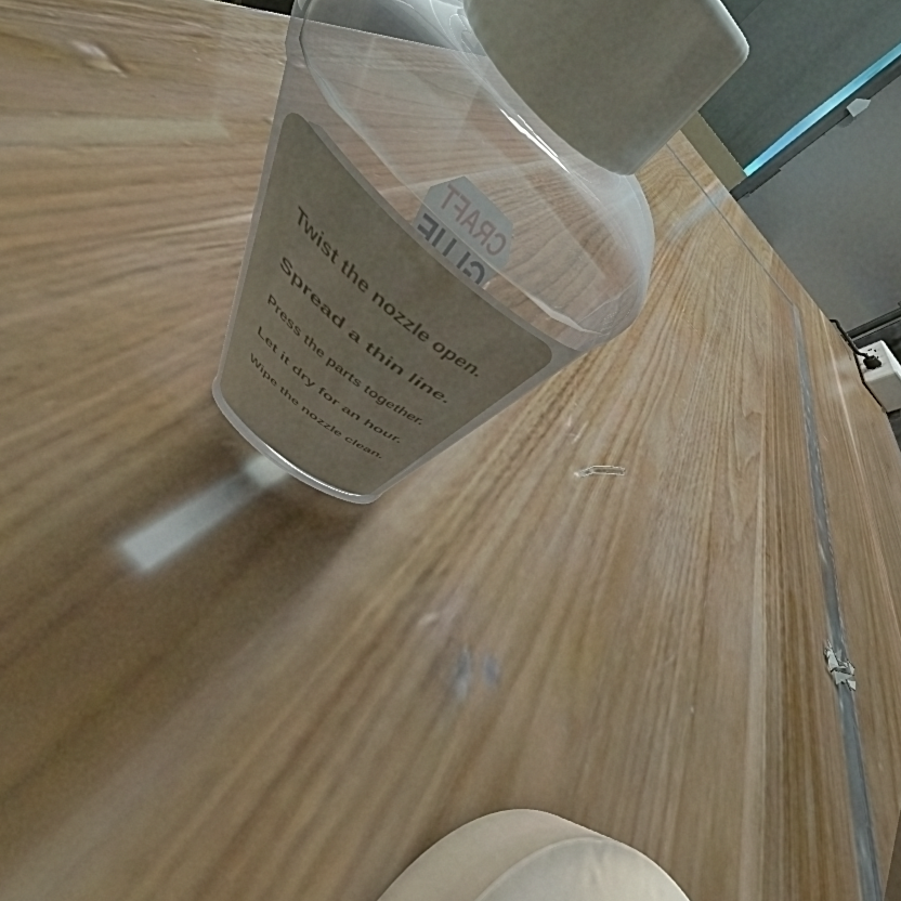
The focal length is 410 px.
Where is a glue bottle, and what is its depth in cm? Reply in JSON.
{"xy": [487, 221], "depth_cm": 4.5}
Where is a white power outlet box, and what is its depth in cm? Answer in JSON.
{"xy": [889, 374], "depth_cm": 69.6}
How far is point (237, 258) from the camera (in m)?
0.132
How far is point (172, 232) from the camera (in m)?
0.123
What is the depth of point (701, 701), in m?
0.164
